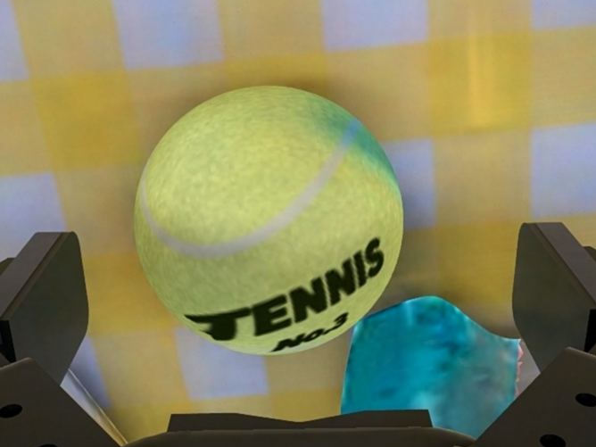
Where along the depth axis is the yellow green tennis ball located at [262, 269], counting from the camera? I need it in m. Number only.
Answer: 0.157
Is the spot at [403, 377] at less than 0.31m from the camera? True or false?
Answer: True
